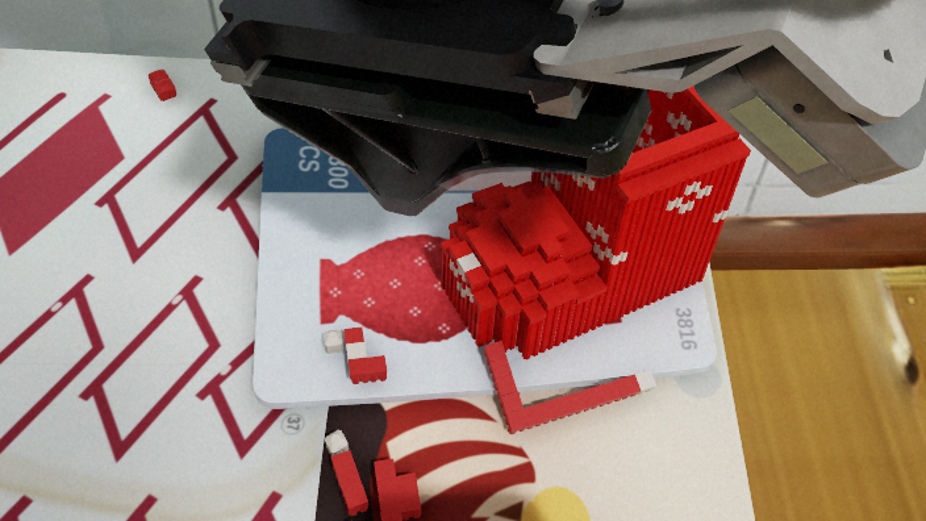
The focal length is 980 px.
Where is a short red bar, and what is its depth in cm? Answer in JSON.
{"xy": [349, 469], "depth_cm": 35.1}
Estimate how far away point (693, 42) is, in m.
0.17
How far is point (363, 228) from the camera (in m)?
0.43
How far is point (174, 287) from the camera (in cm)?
40.0
